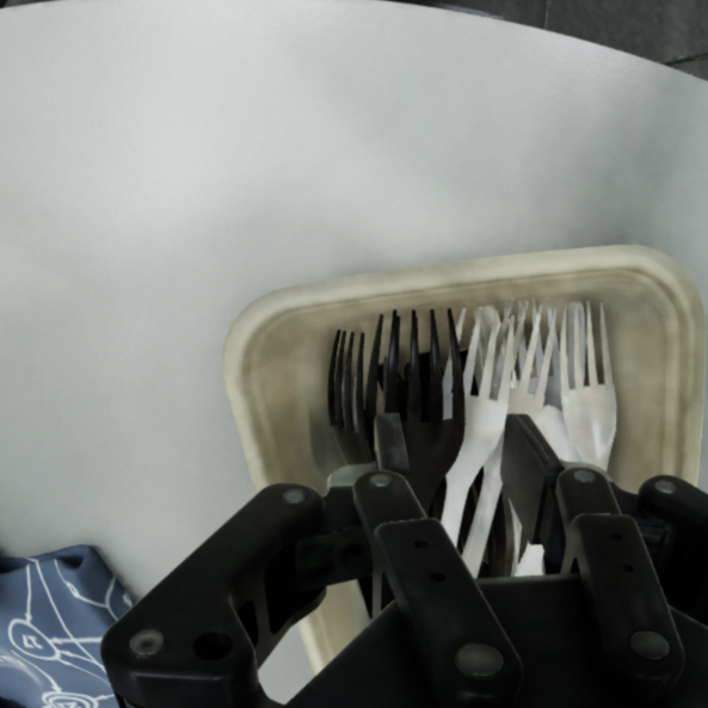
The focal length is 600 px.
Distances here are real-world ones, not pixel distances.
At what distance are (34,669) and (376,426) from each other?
0.26m

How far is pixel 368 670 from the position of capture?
7.5cm

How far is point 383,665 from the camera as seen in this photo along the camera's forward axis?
7.6cm

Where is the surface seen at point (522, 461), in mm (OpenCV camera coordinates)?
(44, 28, 151)

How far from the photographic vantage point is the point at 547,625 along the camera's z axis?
8.3cm

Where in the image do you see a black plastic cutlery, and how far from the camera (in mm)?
[348, 441], 218 mm

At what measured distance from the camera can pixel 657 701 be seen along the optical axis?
66mm

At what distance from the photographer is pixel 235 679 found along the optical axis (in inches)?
2.85

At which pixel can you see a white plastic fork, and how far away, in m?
(487,432), 0.210 m

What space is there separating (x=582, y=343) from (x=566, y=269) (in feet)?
0.18

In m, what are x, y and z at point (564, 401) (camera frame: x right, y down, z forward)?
(0.076, 0.016, 0.207)

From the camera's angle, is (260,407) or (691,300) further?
(260,407)

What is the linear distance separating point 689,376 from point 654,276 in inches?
1.36

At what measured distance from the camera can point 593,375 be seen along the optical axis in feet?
0.68

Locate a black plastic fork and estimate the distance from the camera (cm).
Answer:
(437, 441), 20.3 cm

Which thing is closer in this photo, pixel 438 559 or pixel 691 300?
pixel 438 559

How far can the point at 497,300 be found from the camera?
204 millimetres

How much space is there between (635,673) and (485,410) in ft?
0.48

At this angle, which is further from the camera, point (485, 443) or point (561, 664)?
point (485, 443)

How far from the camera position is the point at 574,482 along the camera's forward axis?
0.12 meters
